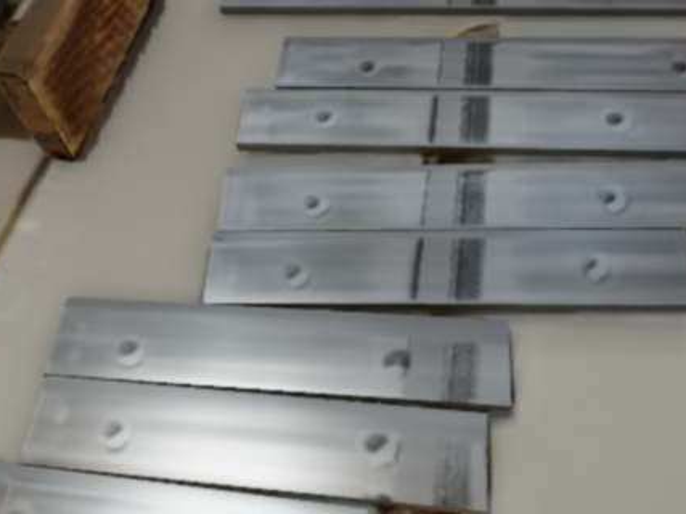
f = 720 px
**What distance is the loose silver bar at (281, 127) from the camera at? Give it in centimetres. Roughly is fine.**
32 centimeters

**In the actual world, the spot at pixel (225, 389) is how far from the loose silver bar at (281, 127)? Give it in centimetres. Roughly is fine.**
12 centimeters

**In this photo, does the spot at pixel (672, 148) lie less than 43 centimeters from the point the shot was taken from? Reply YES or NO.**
YES

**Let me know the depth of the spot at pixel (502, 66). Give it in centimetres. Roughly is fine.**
33 centimeters

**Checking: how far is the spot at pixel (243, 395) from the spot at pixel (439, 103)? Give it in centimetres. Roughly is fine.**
16 centimeters

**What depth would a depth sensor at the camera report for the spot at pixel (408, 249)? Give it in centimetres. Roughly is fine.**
28 centimeters

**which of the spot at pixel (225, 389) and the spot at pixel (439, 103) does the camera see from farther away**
The spot at pixel (439, 103)

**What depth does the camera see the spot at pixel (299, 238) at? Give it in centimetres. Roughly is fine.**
29 centimeters

